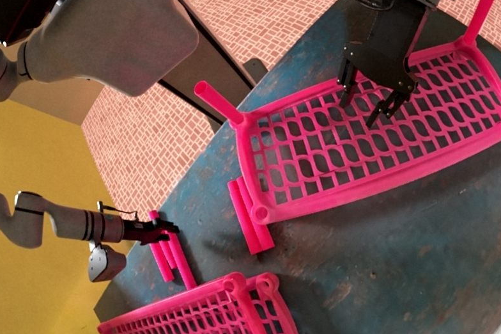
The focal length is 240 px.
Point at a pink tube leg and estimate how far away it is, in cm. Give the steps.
Location: (236, 196)
Opposite edges: (231, 181), (257, 252)
Size in pixels = √((257 - 231)² + (252 - 181)²) = 76 px
Real size ≈ 16.7 cm
Depth = focal length · real size / size in pixels = 240 · 16.7 / 76 = 52.7 cm
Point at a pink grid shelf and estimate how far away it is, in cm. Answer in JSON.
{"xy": [382, 181], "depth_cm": 38.6}
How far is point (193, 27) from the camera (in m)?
0.404
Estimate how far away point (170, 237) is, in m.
0.577
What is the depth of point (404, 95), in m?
0.208
